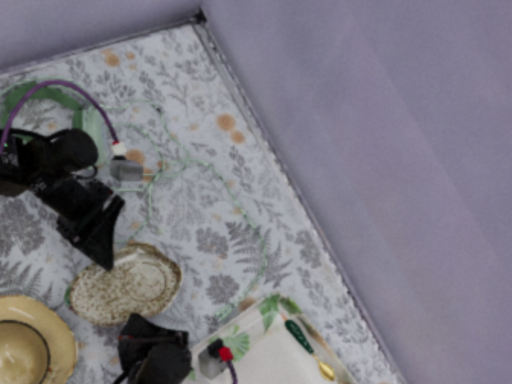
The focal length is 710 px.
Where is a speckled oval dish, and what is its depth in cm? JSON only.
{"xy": [153, 284], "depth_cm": 114.4}
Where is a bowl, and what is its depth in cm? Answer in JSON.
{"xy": [5, 358], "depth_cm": 112.9}
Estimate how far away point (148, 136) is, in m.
1.36
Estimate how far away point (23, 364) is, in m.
1.13
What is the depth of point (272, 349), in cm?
125.6
